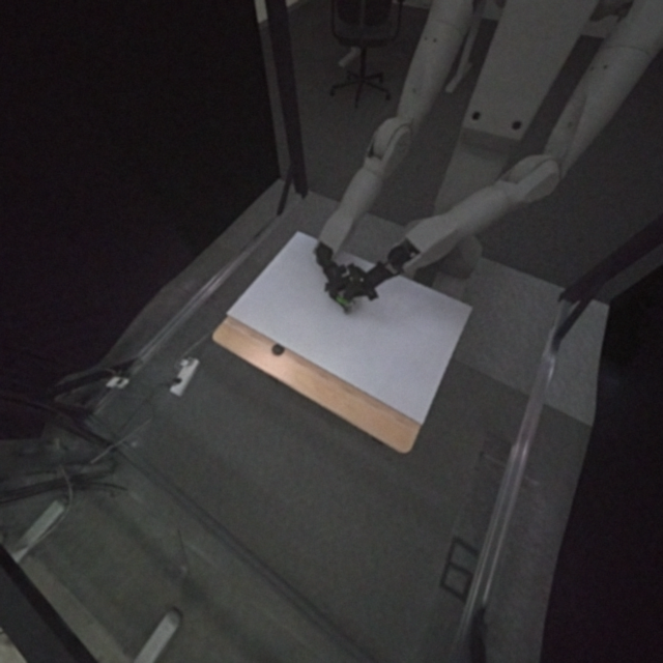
**How far from the camera would you say pixel (456, 0) is?**
That's 694 millimetres.

**what's the gap in depth from pixel (459, 0) to pixel (399, 200)**
Depth difference is 1678 millimetres.

**Tell me the distance between the camera and pixel (447, 244).**
Around 774 millimetres.

**Which one is closer up, pixel (456, 157) or pixel (552, 148)?**
Pixel (552, 148).

**Depth reading at pixel (375, 150)?**
897 millimetres, roughly.

**How far are pixel (552, 148) and pixel (375, 150) from each other?**
Roughly 500 millimetres in a straight line.

**Next, the distance between pixel (447, 244) and pixel (456, 0).**
Best guess: 608 millimetres.

